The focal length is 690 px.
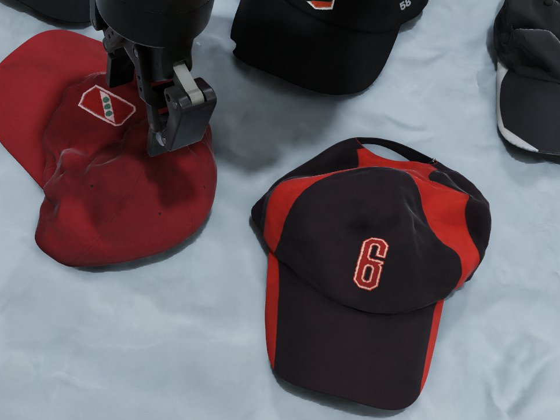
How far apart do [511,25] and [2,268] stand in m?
0.558

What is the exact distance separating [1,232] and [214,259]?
18.9 cm

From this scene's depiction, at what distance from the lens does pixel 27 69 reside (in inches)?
25.92

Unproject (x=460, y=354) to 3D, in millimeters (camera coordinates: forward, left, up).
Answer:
(618, -160, -128)

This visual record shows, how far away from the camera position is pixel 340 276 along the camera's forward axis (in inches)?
22.38

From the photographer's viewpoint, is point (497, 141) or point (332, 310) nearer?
point (332, 310)

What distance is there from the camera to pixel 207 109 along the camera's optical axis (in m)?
0.452

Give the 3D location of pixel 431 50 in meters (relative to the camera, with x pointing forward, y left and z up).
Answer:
(0.780, -0.170, 0.180)

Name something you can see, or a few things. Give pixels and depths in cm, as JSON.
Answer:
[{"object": "dark grey cap", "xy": [538, 28], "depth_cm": 73.5}]

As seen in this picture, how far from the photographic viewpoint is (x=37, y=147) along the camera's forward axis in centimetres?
64.0

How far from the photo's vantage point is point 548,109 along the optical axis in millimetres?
712

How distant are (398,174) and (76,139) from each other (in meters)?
0.290

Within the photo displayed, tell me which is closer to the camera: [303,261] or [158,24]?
[158,24]

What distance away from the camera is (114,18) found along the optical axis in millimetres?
417

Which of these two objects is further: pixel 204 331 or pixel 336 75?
pixel 336 75

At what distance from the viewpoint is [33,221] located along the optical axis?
0.606 meters

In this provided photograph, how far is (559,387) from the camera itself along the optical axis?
1.996 feet

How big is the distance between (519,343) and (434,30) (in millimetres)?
365
